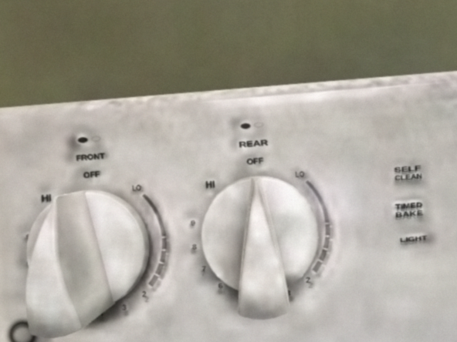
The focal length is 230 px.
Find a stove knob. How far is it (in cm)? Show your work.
Location: (106, 246)
Endpoints: (87, 190), (87, 324)
Span in pixels = 324 − 190 = 134 px
Real span ≈ 5.0 cm
Depth = focal length × real span ÷ span in pixels = 230 × 5.0 ÷ 134 = 8.6 cm
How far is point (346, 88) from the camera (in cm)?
10.4
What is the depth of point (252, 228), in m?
0.08
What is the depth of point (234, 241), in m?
0.10
